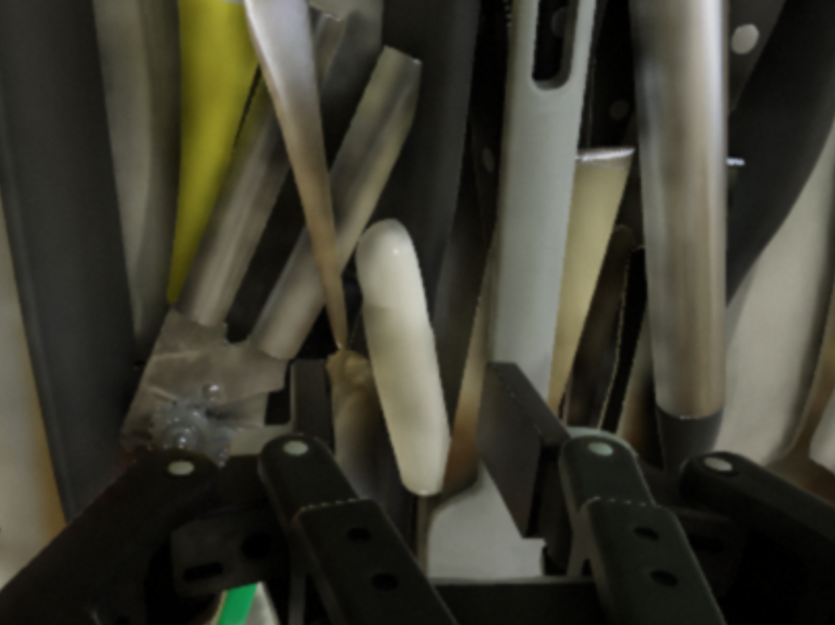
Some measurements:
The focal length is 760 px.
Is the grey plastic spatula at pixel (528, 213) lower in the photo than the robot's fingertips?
No.
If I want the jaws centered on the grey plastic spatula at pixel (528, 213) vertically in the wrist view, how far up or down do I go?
Up by 3.0 cm.
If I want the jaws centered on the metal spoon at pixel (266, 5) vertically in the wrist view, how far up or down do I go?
Up by 8.2 cm.
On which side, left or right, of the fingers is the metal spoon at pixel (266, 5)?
Left.
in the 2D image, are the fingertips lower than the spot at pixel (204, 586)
No.
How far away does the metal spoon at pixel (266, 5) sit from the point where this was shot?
18.3 cm.
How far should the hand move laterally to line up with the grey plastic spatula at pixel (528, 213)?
Right by 4.4 cm.
